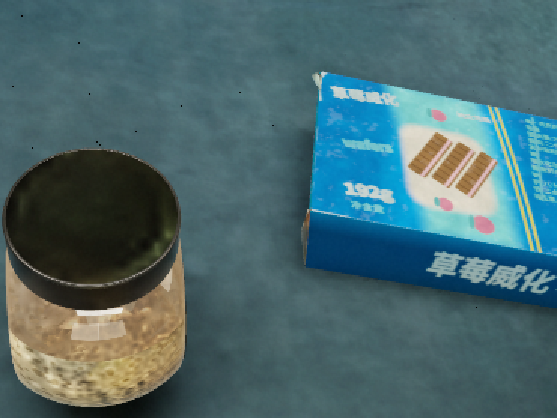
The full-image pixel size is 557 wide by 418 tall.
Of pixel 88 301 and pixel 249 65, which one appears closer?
pixel 88 301

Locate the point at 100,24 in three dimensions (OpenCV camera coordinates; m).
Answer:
(-0.109, -0.113, 0.512)

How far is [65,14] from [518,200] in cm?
29.3

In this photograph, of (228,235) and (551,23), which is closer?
(228,235)

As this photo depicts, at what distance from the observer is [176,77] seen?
1.622 ft

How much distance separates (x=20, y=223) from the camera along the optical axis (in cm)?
29.9

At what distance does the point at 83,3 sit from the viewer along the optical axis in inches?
20.50

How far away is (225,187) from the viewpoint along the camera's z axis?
17.70 inches

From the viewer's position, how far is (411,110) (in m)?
0.442

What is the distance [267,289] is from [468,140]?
132mm

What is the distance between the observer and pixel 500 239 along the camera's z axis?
39.8 cm

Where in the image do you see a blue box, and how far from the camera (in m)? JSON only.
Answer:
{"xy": [399, 196], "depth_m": 0.405}

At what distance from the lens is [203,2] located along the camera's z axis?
0.539 metres

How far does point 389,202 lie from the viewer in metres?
0.401

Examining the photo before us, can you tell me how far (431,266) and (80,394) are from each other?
185 millimetres

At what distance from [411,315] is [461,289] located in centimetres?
3.1

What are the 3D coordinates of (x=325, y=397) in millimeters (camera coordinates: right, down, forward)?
(22, 88, 383)

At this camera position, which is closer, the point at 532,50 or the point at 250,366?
the point at 250,366
